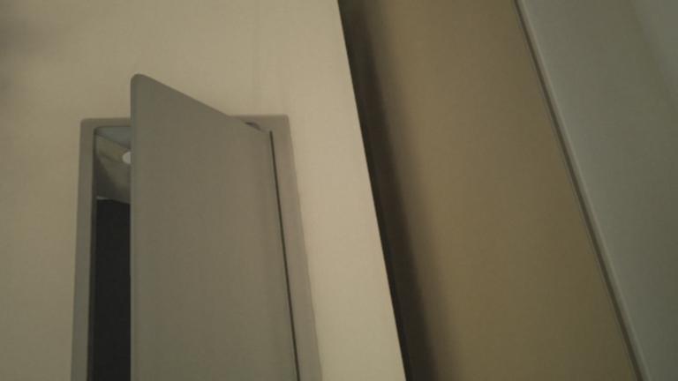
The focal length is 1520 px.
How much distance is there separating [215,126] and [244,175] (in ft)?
0.142

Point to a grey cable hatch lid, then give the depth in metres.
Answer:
(199,175), 0.947 metres

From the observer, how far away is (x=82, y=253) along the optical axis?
3.066 feet

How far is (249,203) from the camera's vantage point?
96.0 cm

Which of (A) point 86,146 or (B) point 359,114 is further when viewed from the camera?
(B) point 359,114

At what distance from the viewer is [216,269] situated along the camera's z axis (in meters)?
0.891

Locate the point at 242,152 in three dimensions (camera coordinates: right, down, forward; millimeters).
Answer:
(-64, -25, 997)

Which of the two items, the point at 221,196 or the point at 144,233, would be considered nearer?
the point at 144,233

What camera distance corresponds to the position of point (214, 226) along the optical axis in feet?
3.018

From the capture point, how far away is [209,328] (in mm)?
849

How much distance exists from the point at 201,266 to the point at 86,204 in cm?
12.3

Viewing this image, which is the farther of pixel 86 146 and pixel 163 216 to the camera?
pixel 86 146

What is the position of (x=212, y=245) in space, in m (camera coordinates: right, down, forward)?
(-0.076, 0.033, 0.905)

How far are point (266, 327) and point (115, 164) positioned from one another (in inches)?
7.74

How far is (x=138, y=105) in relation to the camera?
95.9 centimetres

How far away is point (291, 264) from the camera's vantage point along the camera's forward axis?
93.7 centimetres

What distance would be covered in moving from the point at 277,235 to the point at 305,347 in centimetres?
9.7

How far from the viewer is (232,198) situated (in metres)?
0.952
